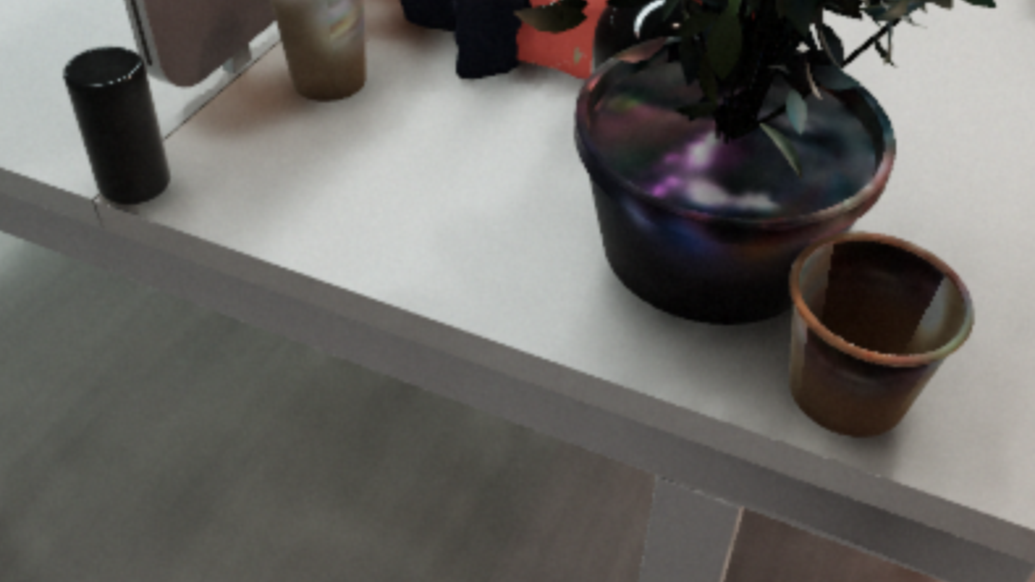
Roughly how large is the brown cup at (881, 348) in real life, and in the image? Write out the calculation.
Real span ≈ 10.1 cm
Endpoints: (881, 233), (881, 434)
Apparent span = 434 − 233 = 201 px
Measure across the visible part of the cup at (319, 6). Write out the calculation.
Real span ≈ 5.8 cm
Endpoints: (273, 6), (363, 6)
Apparent span = 363 − 273 = 90 px
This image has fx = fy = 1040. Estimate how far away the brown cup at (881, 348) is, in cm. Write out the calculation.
Distance from the camera = focal length × real span ÷ apparent span = 1040 × 10.1 ÷ 201 = 52.3 cm
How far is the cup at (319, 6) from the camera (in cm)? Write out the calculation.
Distance from the camera = focal length × real span ÷ apparent span = 1040 × 5.8 ÷ 90 = 67.0 cm
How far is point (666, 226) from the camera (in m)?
0.517
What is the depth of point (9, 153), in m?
0.672
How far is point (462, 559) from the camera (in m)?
1.284
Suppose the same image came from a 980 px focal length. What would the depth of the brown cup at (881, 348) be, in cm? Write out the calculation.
Distance from the camera = focal length × real span ÷ apparent span = 980 × 10.1 ÷ 201 = 49.2 cm
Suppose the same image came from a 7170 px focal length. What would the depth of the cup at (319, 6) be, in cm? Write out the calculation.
Distance from the camera = focal length × real span ÷ apparent span = 7170 × 5.8 ÷ 90 = 462.1 cm
